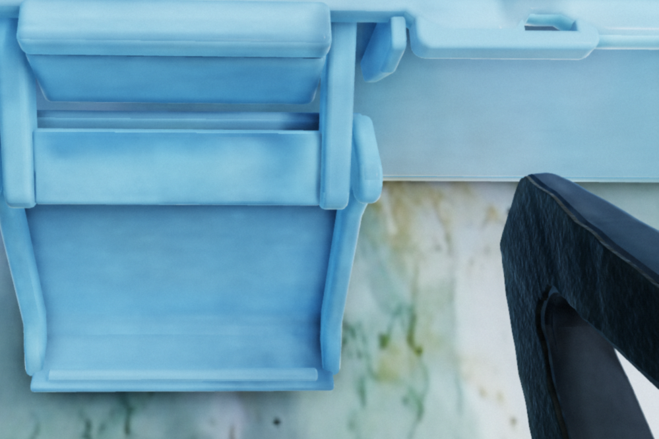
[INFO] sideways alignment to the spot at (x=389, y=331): right: 3 centimetres
